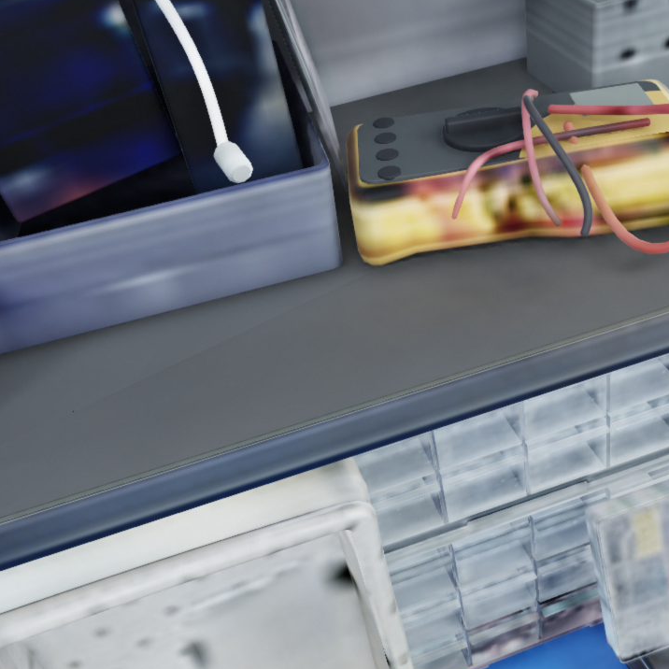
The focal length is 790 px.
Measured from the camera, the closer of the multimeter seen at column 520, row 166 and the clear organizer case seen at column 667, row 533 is the multimeter.
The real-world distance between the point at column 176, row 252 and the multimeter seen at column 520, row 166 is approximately 6.7 inches.
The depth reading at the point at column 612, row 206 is 14.9 inches.
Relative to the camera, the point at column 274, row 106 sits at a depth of 15.6 inches.
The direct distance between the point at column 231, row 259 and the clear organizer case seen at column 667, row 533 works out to 16.0 inches.
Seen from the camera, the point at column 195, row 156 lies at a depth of 16.0 inches.
